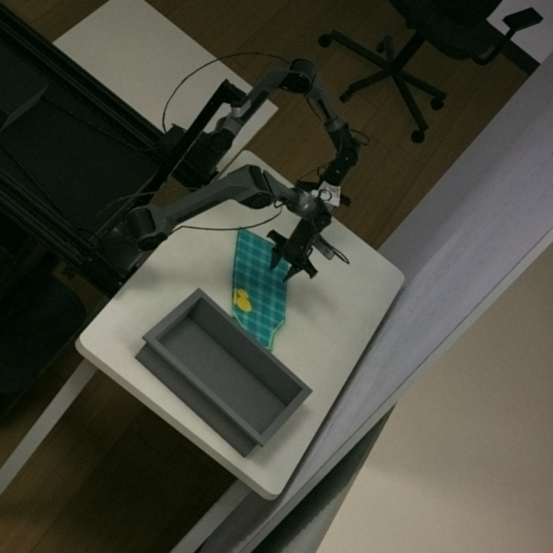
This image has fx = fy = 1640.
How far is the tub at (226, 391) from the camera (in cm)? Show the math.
Actual span ≈ 38.1 cm
Edge pixels: (162, 319), (281, 426)
Span in pixels = √((281 − 162)² + (426 − 319)²) = 160 px
Depth = focal length × actual span ÷ span in pixels = 1640 × 38.1 ÷ 160 = 390.5 cm
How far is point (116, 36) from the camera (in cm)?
483.0
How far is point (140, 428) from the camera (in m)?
4.90
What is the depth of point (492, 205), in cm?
435.0
